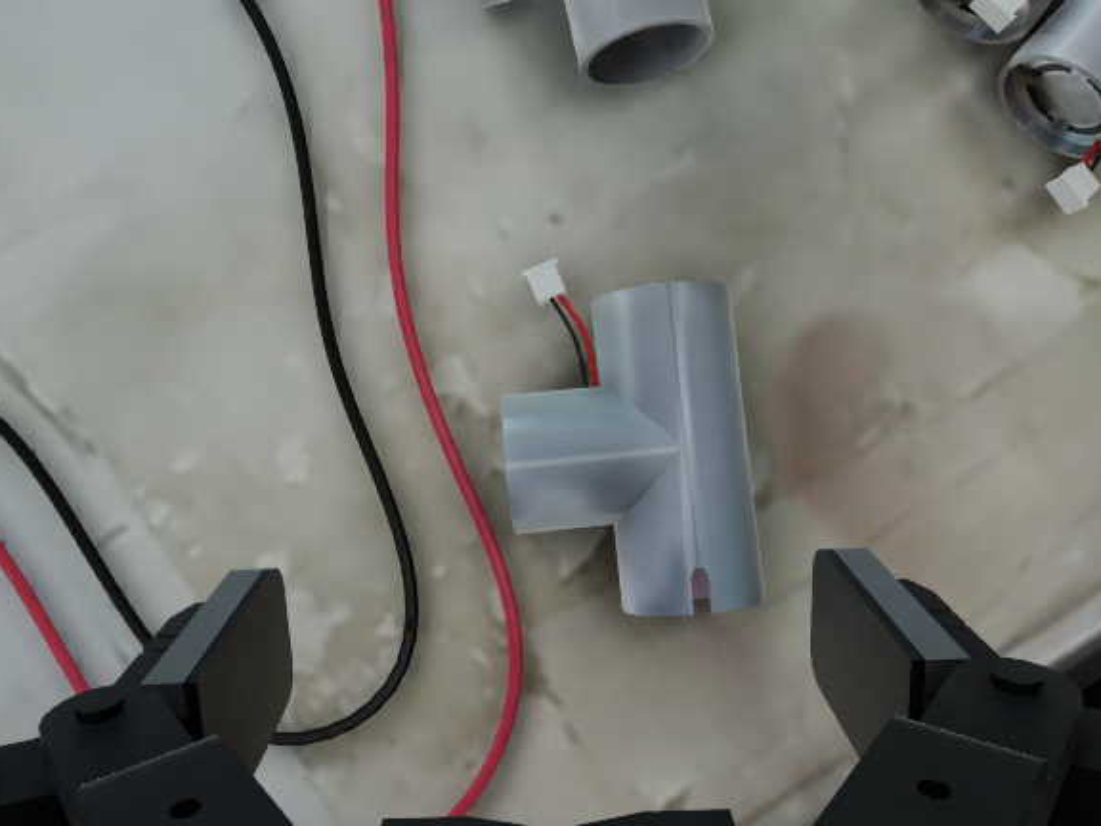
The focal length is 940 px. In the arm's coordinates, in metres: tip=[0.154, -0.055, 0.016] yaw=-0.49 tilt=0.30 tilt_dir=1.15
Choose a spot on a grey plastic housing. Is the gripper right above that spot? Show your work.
Grey plastic housing: at (687, 488)
Going straight down, the gripper lands at: (552, 555)
Error right in the image: about 0.030 m
Error up in the image: about 0.016 m
Image right, in the arm's axes = (cos(yaw), sin(yaw)) = (cos(-0.49), sin(-0.49)) = (0.882, -0.471)
Image up, in the arm's axes = (-sin(yaw), cos(yaw)) = (0.471, 0.882)
Move = error right * image right + error up * image up = 0.030 * (0.882, -0.471) + 0.016 * (0.471, 0.882) = (0.034, 0.000) m
New position = tip + move = (0.154, -0.055) + (0.034, 0.000) = (0.188, -0.055) m
Length of the move = sqrt(0.034^2 + 0.000^2) = 0.034 m
Lined up (within 0.02 m)? 0.034 >= 0.02, so no
